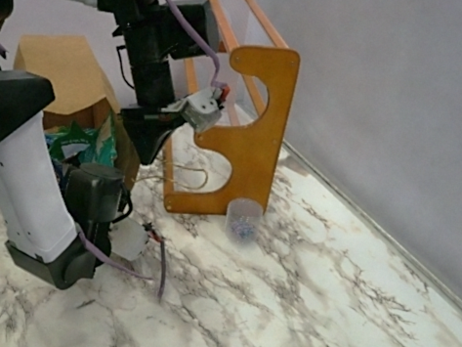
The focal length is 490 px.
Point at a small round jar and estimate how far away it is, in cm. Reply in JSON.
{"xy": [233, 229], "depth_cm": 83.1}
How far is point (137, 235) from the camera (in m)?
0.728
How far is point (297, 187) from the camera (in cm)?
101.0
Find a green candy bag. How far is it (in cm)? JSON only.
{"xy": [70, 142], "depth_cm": 88.0}
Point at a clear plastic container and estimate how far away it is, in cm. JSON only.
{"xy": [237, 204], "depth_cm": 83.7}
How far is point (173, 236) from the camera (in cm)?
84.9
